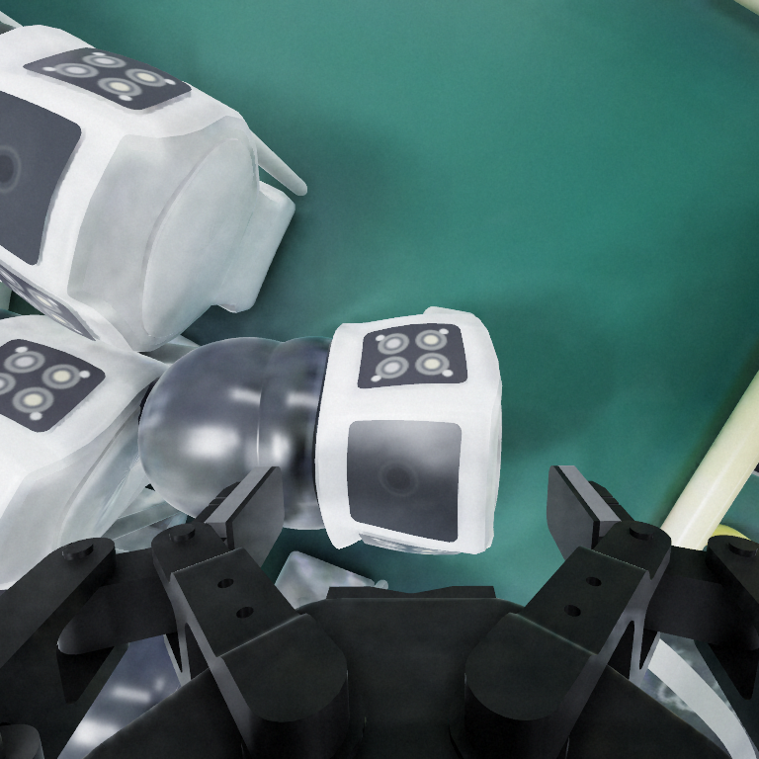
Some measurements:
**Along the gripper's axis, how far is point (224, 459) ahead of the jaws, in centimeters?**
1.4 cm

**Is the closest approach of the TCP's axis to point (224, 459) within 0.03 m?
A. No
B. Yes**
A

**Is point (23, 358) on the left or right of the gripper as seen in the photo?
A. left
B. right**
A

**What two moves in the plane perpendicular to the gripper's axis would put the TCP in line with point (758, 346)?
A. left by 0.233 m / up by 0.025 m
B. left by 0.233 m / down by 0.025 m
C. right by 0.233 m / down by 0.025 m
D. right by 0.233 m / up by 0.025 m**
D

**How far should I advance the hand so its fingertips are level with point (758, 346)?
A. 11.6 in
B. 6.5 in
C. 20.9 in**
B

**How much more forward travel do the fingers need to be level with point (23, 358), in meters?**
0.028 m

